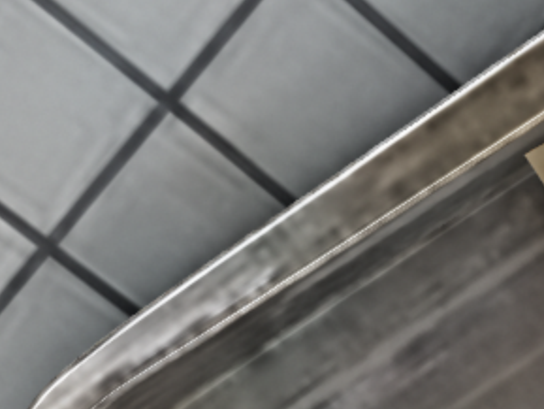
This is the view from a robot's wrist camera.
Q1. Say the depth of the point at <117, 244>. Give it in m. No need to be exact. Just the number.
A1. 0.21

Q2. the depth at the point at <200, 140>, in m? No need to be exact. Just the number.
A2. 0.20

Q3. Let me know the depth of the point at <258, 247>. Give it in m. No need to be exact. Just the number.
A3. 0.19

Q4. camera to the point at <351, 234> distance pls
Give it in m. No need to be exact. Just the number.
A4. 0.19

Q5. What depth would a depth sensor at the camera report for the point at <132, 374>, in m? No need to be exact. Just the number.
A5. 0.19

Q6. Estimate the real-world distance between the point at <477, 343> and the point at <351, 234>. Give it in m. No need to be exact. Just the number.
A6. 0.04

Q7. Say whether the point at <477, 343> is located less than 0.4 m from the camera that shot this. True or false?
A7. true

